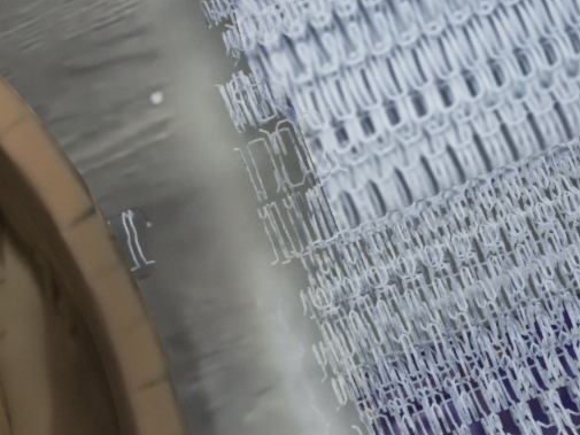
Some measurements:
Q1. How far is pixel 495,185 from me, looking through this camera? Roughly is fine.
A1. 0.38 m.

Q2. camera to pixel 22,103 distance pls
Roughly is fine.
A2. 0.35 m.

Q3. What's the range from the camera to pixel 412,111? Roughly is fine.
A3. 0.38 m.

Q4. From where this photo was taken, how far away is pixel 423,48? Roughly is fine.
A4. 0.39 m.

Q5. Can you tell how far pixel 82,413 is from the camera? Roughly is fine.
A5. 0.34 m.

